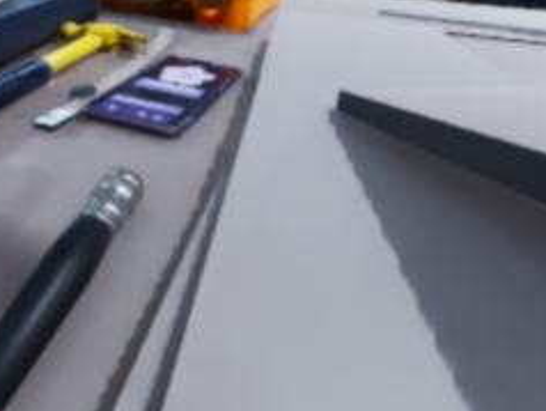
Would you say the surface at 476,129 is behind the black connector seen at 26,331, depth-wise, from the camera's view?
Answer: Yes
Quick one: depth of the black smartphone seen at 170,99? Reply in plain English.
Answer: The black smartphone seen at 170,99 sits 26.7cm from the camera.
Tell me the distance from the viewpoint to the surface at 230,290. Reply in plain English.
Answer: The surface at 230,290 appears at a camera distance of 10.3cm.
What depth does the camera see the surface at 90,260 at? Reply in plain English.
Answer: Measured from the camera, the surface at 90,260 is 12.4cm away.
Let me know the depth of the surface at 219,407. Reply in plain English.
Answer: Seen from the camera, the surface at 219,407 lies at a depth of 7.9cm.
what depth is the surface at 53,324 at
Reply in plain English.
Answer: Seen from the camera, the surface at 53,324 lies at a depth of 10.5cm.
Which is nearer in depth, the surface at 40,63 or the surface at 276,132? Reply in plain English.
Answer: From the camera's viewpoint, the closer of the surface at 40,63 and the surface at 276,132 is the surface at 276,132.
